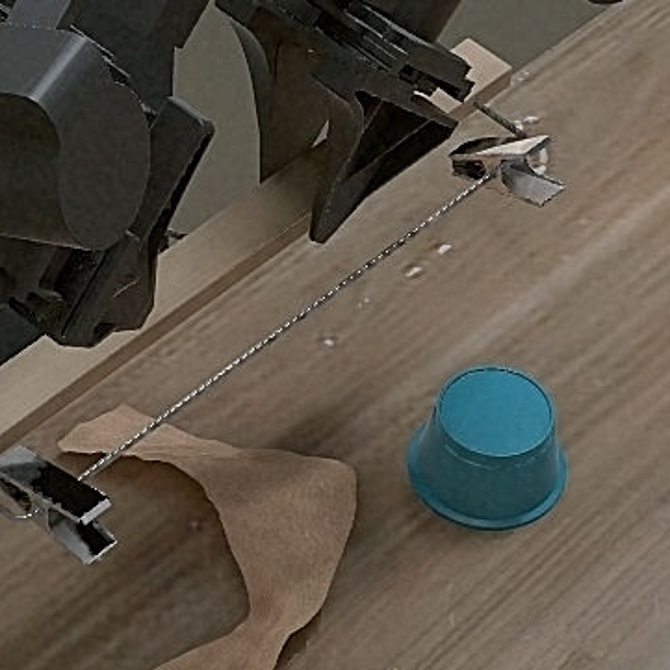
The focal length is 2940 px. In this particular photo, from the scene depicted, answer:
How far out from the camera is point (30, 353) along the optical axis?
3.952 ft

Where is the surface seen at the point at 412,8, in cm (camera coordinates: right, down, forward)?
(3.2, -13.3, 120.3)

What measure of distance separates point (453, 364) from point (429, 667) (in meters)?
0.180

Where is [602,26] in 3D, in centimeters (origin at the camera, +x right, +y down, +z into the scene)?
(14.5, -16.7, 159.8)

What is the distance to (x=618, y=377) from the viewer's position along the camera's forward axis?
1431 millimetres

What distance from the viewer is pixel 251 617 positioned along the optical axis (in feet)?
4.320

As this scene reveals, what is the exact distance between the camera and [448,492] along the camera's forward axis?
53.55 inches

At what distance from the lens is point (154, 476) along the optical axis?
4.501ft

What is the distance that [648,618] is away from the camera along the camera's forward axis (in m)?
1.335

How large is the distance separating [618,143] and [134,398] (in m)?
0.308

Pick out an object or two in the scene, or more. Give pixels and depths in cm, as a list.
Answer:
- blue cup (516, 453): 133.9 cm
- long wooden beam (232, 229): 125.5 cm

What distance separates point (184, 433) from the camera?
1.389m

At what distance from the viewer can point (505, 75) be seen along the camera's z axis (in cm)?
132.8
